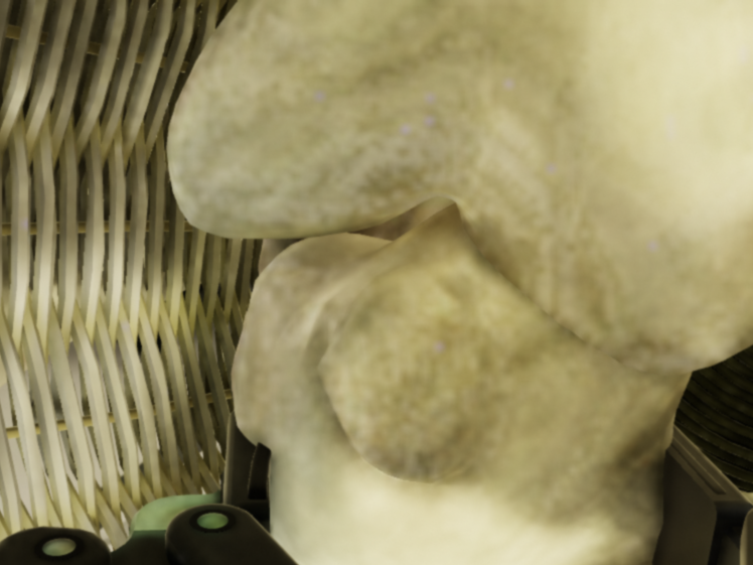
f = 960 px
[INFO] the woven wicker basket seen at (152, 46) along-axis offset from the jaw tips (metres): 0.04
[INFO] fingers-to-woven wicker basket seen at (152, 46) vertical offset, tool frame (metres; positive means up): +0.07
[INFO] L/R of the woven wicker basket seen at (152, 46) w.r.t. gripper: left
